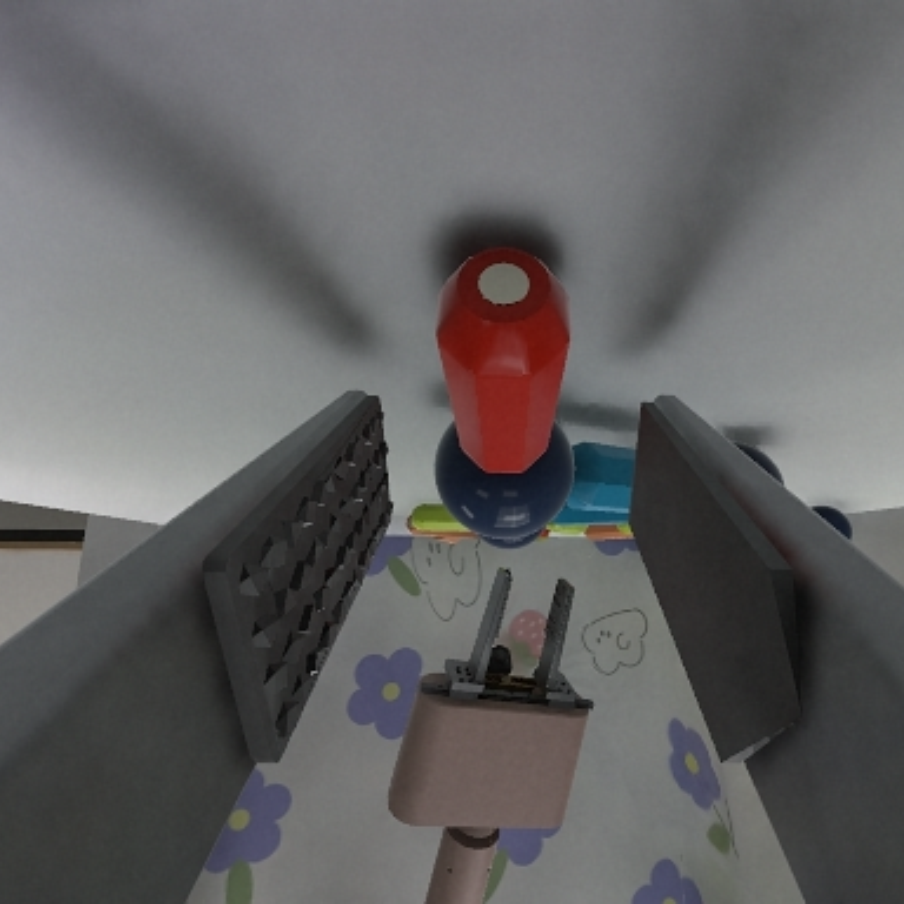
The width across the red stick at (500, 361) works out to 0.7 inches.
